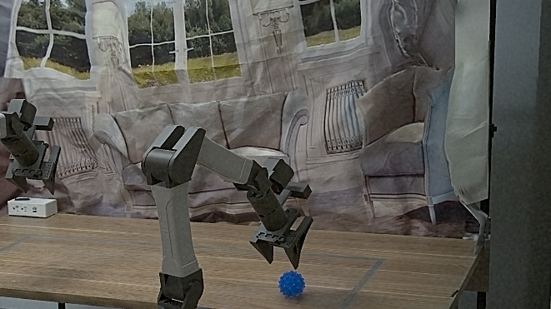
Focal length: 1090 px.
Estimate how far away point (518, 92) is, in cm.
353.3
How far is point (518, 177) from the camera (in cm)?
360.1
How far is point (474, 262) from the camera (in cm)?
278.0
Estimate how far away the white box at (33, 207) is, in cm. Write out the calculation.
Physical span ≈ 15.7 cm
Endpoints: (7, 206), (57, 209)
Span in the image = √((57 − 7)² + (209 − 206)²) = 50 px
Distance from the camera = focal length × physical span ÷ span in the image = 1090 × 15.7 ÷ 50 = 342.3 cm
